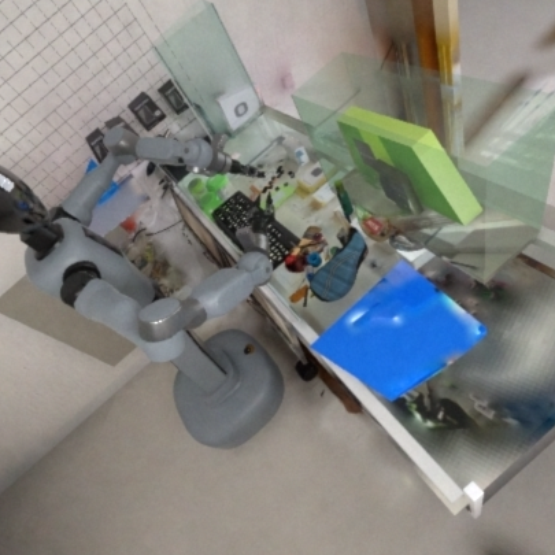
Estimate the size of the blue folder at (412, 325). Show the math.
True size ≈ 29.9 cm
Opposite edges: (357, 378), (446, 294)
Size in pixels = √((446 - 357)² + (378 - 294)²) = 122 px
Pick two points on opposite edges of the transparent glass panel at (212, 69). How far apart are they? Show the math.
True size ≈ 29.1 cm
Opposite edges: (179, 92), (237, 53)
Size in pixels = √((237 - 179)² + (92 - 53)²) = 70 px
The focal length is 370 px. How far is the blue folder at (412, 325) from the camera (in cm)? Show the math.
Distance from the camera = focal length × true size / size in pixels = 370 × 29.9 / 122 = 90.7 cm
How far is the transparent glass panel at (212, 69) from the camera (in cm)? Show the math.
Distance from the camera = focal length × true size / size in pixels = 370 × 29.1 / 70 = 153.8 cm
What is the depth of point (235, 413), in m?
1.774
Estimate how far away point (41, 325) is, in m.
1.990
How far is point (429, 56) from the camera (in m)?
1.925
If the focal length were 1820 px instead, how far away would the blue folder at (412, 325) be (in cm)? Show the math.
Distance from the camera = focal length × true size / size in pixels = 1820 × 29.9 / 122 = 446.0 cm
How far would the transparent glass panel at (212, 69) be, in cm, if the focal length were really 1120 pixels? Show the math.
Distance from the camera = focal length × true size / size in pixels = 1120 × 29.1 / 70 = 465.6 cm
